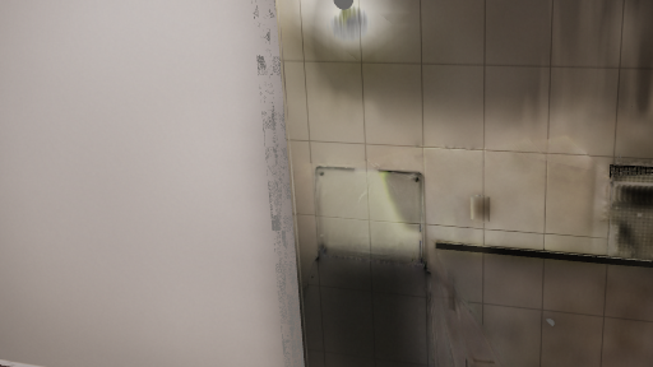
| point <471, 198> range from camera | 379 centimetres |
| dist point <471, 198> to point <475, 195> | 2 centimetres |
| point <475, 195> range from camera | 378 centimetres |
